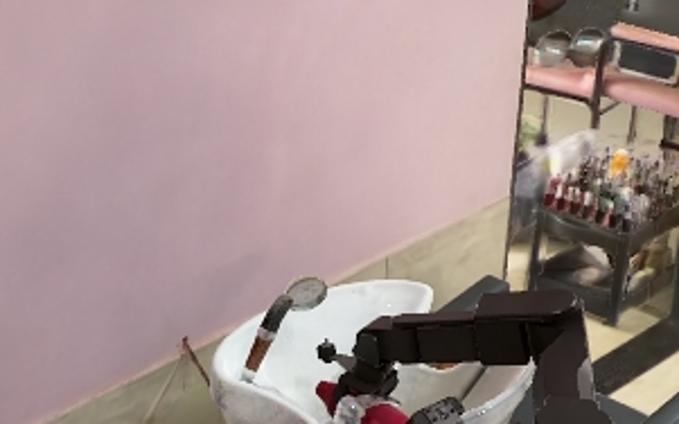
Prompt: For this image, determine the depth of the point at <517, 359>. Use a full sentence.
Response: Relative to the camera, the point at <517, 359> sits at a depth of 10.6 ft.

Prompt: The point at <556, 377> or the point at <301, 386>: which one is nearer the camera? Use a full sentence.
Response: Of the point at <556, 377> and the point at <301, 386>, the lower depth value goes to the point at <556, 377>.

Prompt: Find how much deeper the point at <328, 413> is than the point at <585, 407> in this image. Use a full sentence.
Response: Compared with the point at <585, 407>, the point at <328, 413> is farther from the lens by 1.7 ft.

